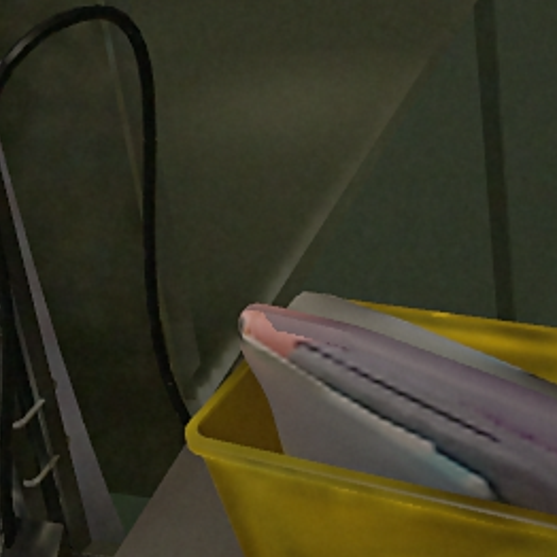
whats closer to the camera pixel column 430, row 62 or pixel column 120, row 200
pixel column 120, row 200

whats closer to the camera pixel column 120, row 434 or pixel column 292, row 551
pixel column 292, row 551

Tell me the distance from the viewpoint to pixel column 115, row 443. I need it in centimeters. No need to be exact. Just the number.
63

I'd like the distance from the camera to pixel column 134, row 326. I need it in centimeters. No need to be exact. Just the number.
58

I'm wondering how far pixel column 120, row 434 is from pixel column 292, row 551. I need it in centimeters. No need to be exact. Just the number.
21

